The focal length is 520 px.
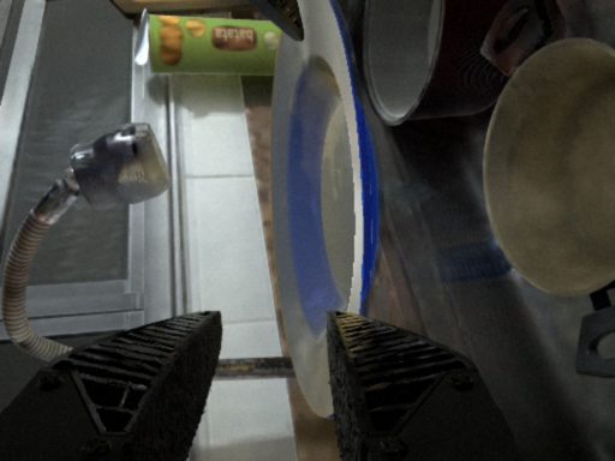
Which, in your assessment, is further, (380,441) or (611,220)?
(611,220)

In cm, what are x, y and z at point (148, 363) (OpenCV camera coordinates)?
(-3.3, 2.8, 10.9)

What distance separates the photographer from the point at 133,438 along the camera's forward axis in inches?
3.36

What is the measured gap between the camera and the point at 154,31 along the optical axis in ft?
2.257

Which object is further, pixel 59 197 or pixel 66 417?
pixel 59 197

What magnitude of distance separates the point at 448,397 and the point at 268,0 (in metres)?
0.240

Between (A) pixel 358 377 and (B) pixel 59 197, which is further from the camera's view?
(B) pixel 59 197

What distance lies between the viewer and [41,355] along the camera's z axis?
0.411 meters

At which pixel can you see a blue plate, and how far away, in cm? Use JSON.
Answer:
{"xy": [347, 190], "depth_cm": 29.5}

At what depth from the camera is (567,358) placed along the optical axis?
0.441 meters

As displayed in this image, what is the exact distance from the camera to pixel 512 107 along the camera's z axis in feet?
1.339

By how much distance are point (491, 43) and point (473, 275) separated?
207 millimetres

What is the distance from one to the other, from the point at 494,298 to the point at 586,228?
107 millimetres

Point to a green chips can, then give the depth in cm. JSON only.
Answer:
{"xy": [227, 52], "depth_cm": 71.6}

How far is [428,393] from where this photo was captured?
0.097 metres

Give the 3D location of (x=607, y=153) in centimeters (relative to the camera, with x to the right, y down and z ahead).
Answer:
(22.2, -5.7, 38.9)

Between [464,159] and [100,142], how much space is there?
0.390m

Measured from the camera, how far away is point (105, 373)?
10.5 centimetres

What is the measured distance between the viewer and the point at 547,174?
43.2cm
